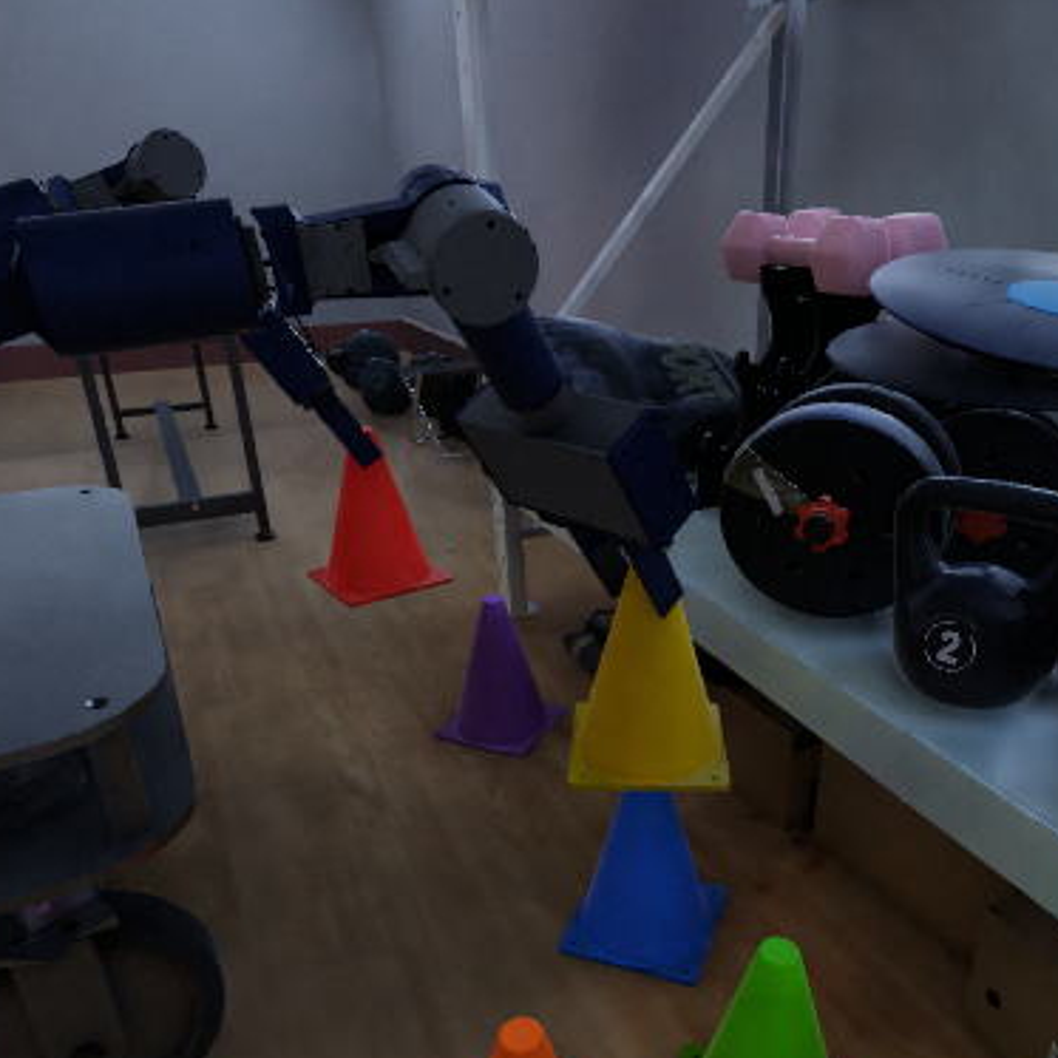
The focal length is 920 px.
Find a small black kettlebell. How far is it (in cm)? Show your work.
Pixel: (999, 616)
Opposite edges: (993, 708), (999, 482)
Size in the image = √((999 - 993)² + (708 - 482)²) = 226 px
Actual size ≈ 16.5 cm
Depth = focal length · actual size / size in the image = 920 · 16.5 / 226 = 67.2 cm
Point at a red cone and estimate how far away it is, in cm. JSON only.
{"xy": [375, 560], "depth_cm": 102.1}
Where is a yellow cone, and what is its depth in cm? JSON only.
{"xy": [633, 707], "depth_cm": 71.4}
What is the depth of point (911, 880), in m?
0.846
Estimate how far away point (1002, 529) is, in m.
0.817
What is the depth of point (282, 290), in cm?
43.1
